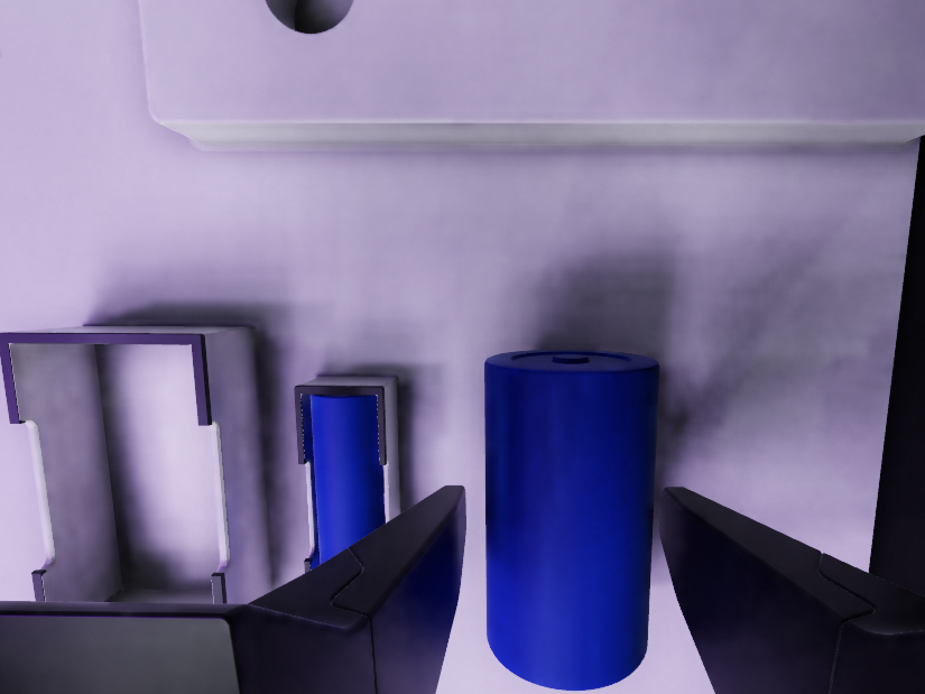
Fingertips: closer than 30 millimeters to point (x=619, y=244)? True or false? -> False
Check: point (x=399, y=359) lies to the left of the end effector? True or false? -> True
In the gripper's own frame, what's the up/down move from the current aim to point (x=399, y=359)? -> In the wrist view, the vertical jog that puts the tool tip in line with point (x=399, y=359) is 28 millimeters up.
Looking at the image, how far left or right of the fingertips is point (x=1, y=574)? -> The lateral offset of point (x=1, y=574) from the gripper fingertips is 134 millimeters left.
how much further does the gripper need to advance to be level with point (x=1, y=574) -> To be level with point (x=1, y=574), the gripper must still advance 12 millimeters.
